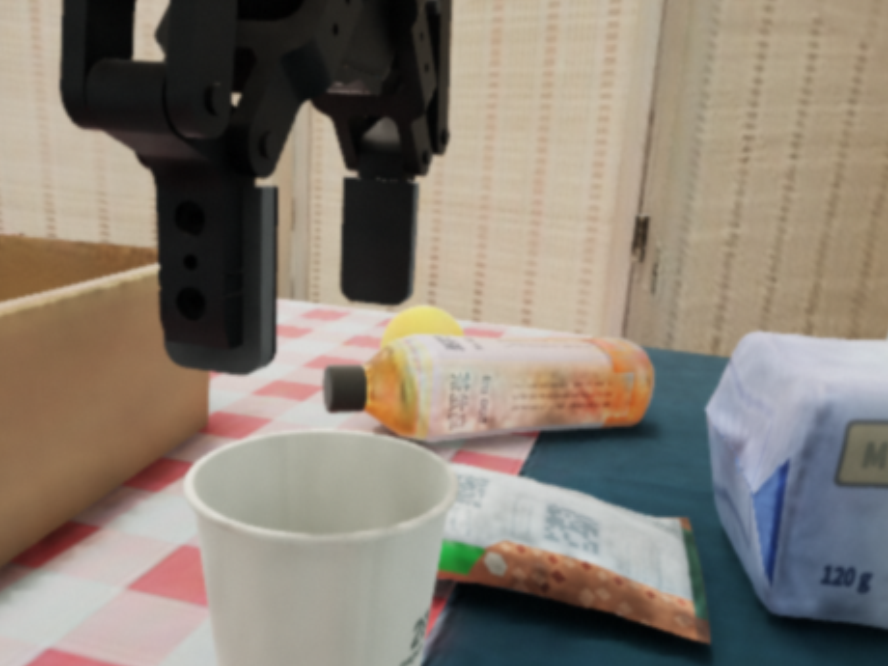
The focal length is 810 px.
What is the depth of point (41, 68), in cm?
101.6
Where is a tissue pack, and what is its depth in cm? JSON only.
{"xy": [871, 427], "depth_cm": 29.1}
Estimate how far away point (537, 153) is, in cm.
85.1
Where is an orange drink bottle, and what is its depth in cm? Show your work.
Location: (609, 392)
Opposite edges: (366, 388), (654, 388)
Apparent span = 654 - 366 = 288 px
True span ≈ 18.7 cm
Distance = focal length · true span / apparent span = 810 · 18.7 / 288 = 52.6 cm
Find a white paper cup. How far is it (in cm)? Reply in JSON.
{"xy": [329, 510], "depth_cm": 25.7}
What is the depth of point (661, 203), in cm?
79.9
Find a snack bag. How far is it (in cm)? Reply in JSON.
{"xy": [541, 524], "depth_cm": 32.5}
